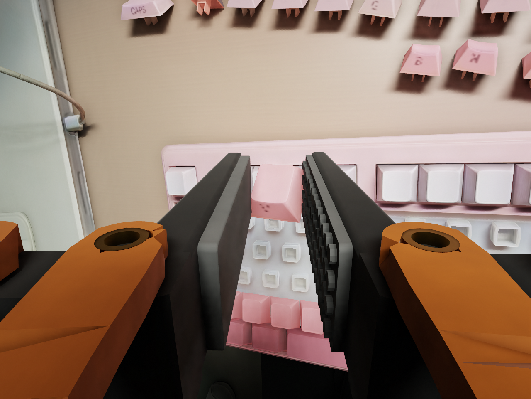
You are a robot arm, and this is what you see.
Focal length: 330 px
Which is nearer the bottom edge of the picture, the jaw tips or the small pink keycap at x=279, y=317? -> the small pink keycap at x=279, y=317
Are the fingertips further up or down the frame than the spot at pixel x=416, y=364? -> up
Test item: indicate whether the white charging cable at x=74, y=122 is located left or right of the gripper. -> left
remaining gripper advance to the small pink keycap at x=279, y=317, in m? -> 0.058 m
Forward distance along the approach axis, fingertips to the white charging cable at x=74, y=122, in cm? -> 15.1 cm
